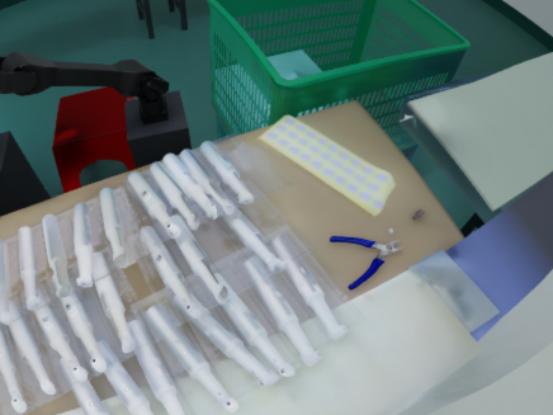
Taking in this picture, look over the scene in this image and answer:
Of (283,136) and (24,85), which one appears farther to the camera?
(283,136)

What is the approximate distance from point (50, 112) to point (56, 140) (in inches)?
37.97

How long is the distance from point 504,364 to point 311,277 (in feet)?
1.16

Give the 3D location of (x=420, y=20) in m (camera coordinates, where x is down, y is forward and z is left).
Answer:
(-0.669, 1.167, -0.542)

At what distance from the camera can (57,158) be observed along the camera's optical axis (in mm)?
1133

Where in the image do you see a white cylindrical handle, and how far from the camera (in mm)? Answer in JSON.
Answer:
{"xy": [83, 222], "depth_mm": 576}

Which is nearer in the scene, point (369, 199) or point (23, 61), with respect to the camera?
point (23, 61)

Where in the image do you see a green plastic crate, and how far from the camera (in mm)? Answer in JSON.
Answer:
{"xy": [272, 85], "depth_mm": 852}

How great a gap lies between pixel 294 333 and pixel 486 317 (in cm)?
35.8

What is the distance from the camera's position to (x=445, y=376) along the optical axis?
510 millimetres

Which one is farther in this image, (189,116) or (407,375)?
(189,116)

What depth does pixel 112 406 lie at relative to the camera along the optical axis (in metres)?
0.45

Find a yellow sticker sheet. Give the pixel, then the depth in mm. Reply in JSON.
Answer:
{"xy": [359, 171], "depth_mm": 747}

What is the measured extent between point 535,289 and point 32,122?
7.724ft

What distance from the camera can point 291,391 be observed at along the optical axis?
494mm

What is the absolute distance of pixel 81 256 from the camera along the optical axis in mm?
522

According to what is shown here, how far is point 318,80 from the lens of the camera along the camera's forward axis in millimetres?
823

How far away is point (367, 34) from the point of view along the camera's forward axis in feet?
4.79

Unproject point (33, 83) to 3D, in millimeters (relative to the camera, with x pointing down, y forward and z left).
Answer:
(-195, 476, 386)

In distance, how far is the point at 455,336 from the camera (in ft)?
1.80
